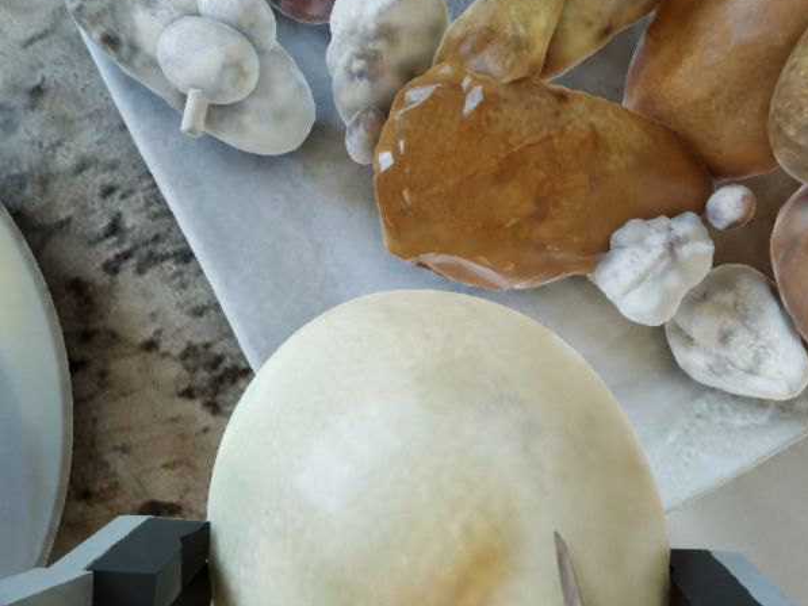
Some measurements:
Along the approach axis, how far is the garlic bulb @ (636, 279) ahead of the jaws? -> Around 7.3 cm.
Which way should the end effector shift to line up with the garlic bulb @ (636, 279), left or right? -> Right.
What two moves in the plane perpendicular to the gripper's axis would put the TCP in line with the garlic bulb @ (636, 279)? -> Right by 6.4 cm, up by 4.9 cm.
